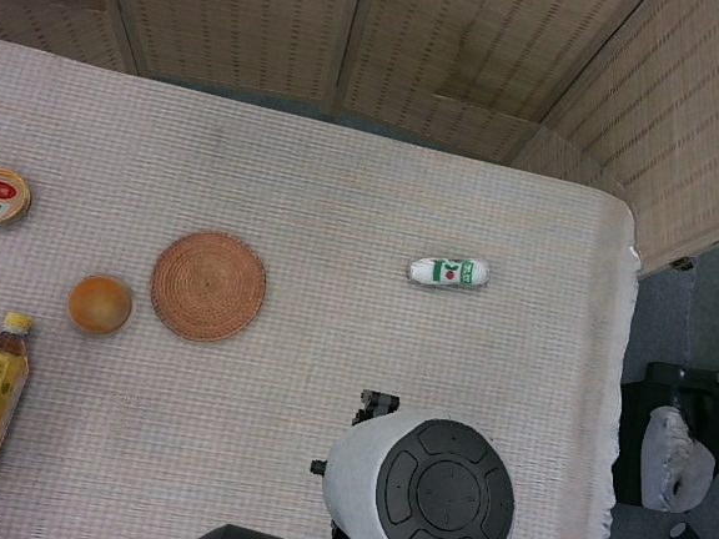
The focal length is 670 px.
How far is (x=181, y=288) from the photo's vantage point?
3.120ft

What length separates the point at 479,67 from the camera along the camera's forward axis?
1.475 metres

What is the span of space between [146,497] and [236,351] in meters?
0.218

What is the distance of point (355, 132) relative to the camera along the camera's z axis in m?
1.054

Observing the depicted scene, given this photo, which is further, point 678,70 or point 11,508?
point 678,70

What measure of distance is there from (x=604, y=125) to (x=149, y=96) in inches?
32.78

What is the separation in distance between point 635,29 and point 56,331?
1.077 meters

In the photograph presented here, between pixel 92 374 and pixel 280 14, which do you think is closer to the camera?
pixel 92 374

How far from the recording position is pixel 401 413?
0.361 meters

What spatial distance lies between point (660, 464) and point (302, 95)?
1292mm

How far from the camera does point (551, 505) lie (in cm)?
94.6

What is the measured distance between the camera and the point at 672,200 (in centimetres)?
100.7

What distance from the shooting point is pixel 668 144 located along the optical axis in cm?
103.7

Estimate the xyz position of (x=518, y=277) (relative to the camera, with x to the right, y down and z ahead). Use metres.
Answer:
(0.249, 0.013, 1.029)

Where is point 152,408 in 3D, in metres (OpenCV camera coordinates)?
(-0.276, 0.187, 0.912)

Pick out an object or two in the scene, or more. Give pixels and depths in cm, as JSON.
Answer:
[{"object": "orange jelly cup", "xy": [106, 316], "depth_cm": 89.3}, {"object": "brown woven coaster", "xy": [211, 298], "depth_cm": 95.3}, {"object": "round gold tin", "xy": [0, 191], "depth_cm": 93.6}, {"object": "drink bottle", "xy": [0, 383], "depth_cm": 84.2}]

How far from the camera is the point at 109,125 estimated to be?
1.004m

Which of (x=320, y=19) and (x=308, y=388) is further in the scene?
(x=320, y=19)
